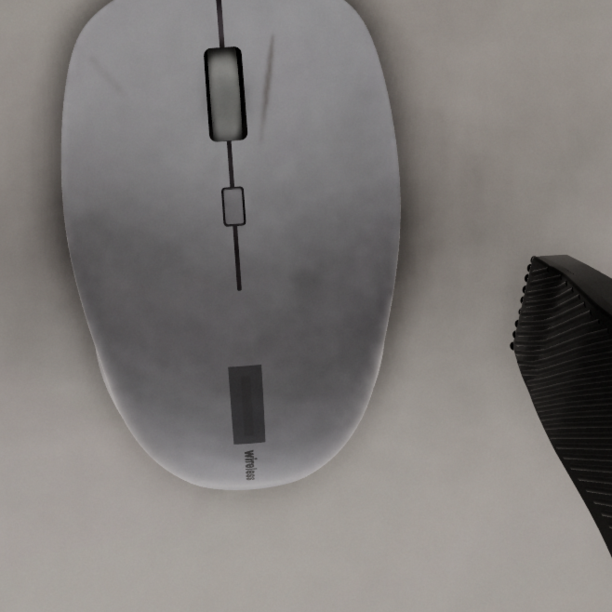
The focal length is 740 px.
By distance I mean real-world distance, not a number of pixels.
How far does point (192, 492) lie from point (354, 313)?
0.07 meters

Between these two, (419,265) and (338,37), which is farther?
(419,265)

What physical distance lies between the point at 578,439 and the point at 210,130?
0.08 metres

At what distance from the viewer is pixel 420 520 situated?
182 millimetres

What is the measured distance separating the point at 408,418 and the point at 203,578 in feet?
0.20

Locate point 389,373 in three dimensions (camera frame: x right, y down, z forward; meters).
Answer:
(0.018, 0.015, 0.168)

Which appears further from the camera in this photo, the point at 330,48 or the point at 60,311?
the point at 60,311

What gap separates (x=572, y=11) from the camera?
0.14 metres

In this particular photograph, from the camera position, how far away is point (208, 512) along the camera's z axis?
0.574 feet

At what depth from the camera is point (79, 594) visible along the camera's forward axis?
17.9 centimetres

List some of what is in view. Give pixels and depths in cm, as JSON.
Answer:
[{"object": "grey mouse", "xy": [237, 122], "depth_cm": 12.0}]

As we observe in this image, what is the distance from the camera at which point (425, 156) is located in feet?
0.50

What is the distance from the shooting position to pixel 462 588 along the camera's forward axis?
0.625 feet

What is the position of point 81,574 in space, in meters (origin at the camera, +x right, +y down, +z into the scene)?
(-0.053, 0.063, 0.177)

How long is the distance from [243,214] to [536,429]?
0.09m

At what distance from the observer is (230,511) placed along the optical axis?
6.91 inches

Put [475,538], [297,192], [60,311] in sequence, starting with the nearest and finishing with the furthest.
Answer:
[297,192] → [60,311] → [475,538]

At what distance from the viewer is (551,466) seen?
18.1 centimetres
